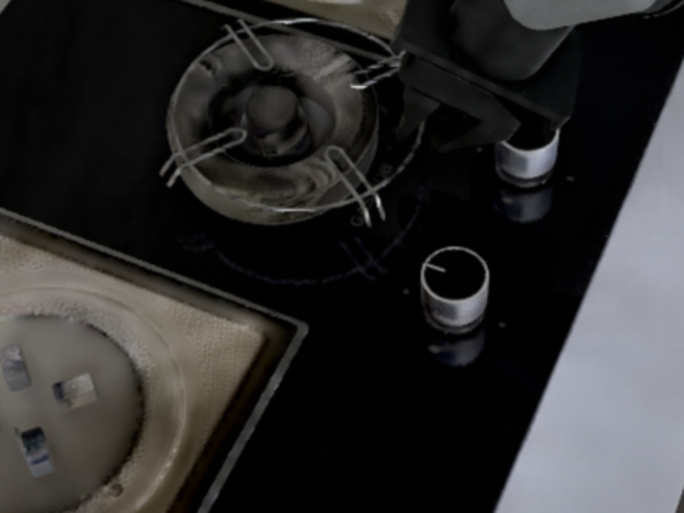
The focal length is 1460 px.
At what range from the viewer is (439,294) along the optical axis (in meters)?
0.79

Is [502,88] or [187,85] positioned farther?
[187,85]

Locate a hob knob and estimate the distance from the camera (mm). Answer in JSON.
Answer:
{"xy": [460, 296], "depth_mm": 783}

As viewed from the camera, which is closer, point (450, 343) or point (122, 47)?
point (450, 343)

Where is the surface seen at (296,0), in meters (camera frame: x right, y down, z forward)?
(-0.030, -0.168, 0.952)

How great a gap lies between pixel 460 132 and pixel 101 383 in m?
0.24

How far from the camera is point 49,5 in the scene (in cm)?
96.7

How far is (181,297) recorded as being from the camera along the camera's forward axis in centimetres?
82.7

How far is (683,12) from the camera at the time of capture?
3.073 ft

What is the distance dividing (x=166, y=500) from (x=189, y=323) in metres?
0.11

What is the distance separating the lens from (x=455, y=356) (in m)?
0.80

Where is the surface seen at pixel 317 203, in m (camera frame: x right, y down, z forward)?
(-0.014, -0.031, 0.846)

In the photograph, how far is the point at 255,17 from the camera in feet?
3.11

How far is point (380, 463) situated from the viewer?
769 mm

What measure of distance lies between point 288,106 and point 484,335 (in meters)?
0.18

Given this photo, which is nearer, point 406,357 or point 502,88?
point 502,88

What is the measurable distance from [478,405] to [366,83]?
0.687ft

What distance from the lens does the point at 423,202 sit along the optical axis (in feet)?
2.83
